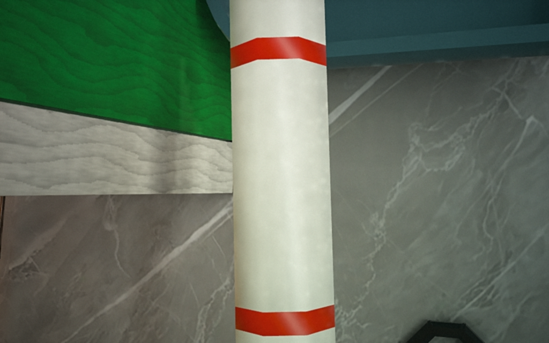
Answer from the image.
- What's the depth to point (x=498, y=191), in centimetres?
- 23.1 centimeters
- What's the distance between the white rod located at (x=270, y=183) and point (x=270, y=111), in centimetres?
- 1.3 centimeters
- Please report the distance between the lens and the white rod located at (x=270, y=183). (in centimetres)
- 8.4 centimeters
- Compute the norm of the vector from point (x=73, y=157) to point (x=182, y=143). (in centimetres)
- 6.6 centimeters
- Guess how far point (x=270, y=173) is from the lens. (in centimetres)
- 8.4 centimeters
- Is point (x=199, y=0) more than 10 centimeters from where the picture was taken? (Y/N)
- Y
